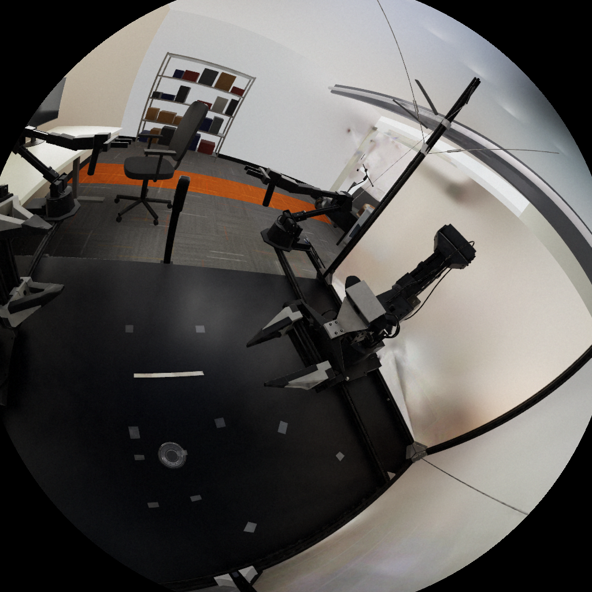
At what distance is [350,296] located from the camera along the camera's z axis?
11.54 inches

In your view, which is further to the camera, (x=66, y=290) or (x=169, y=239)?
(x=169, y=239)

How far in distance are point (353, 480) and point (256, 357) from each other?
0.392 meters

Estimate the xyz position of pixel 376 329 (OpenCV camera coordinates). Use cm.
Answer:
(10.9, 4.6, 28.2)

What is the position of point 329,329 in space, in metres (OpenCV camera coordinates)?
(0.051, 0.051, 0.326)

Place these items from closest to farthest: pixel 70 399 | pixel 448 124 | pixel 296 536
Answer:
pixel 70 399
pixel 296 536
pixel 448 124

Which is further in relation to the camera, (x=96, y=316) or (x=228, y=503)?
(x=96, y=316)

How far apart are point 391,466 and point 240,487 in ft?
1.382

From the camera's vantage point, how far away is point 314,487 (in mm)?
339

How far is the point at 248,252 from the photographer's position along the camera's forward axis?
205.4cm

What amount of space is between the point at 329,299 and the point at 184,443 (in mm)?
671

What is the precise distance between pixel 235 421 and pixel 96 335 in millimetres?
343

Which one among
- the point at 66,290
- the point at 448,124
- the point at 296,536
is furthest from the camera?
the point at 448,124

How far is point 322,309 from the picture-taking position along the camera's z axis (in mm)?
760

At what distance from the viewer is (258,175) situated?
0.601m

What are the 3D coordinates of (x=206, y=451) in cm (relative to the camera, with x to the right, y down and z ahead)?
(-16.2, 28.2, 30.7)

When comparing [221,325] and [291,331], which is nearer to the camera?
[291,331]

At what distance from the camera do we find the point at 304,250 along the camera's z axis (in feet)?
3.036

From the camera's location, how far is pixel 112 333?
0.345 meters

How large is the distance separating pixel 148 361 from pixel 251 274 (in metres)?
0.416

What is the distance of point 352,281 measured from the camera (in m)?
0.305

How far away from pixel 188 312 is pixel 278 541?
54.5cm

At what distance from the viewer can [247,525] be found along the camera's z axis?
0.232 m
